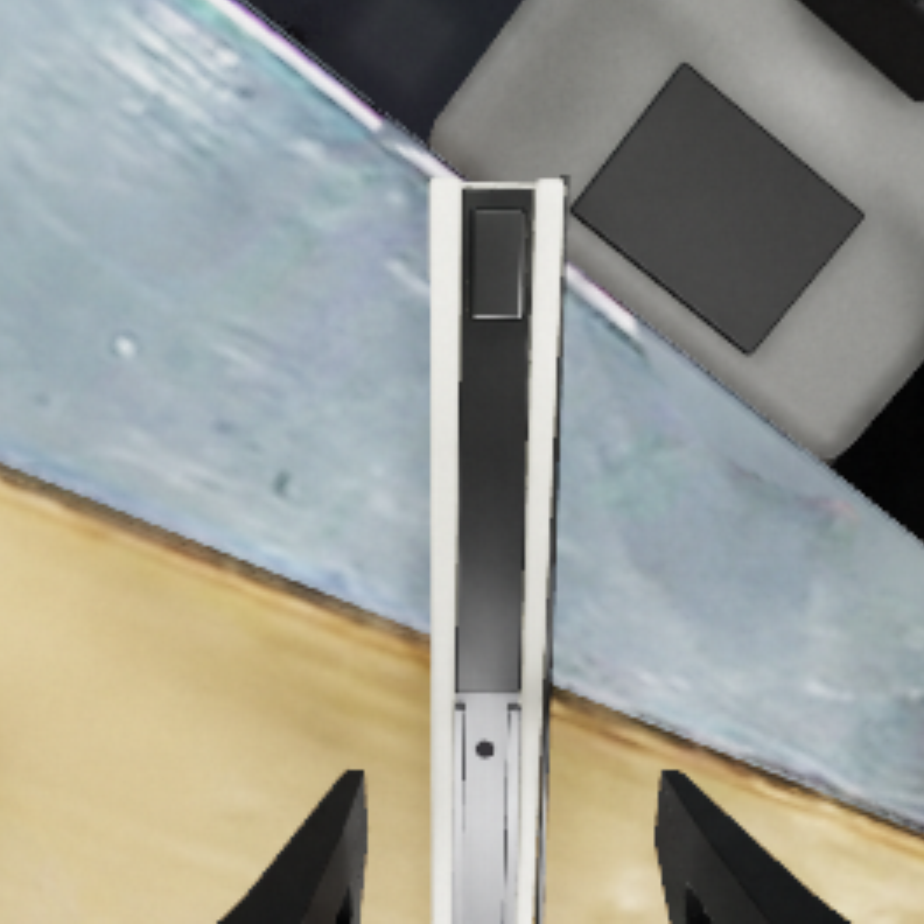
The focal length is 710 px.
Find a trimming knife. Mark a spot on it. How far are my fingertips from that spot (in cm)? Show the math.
Where the fingertips would meet: pixel (511, 801), depth ≈ 11.0 cm
Trimming knife: pixel (509, 362), depth ≈ 10.5 cm
Forward = object depth − fingertip depth = 10.5 − 11.0 = -0.5 cm
Right of the fingertips ≈ -0.1 cm
Down from the fingertips ≈ -6.7 cm
Total distance = √(forward² + right² + down²) = √((-0.5)² + (-0.1)² + (-6.7)²) = 6.7 cm
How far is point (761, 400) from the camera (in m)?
0.63
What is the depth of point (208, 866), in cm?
12.2
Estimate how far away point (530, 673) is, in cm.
11.0
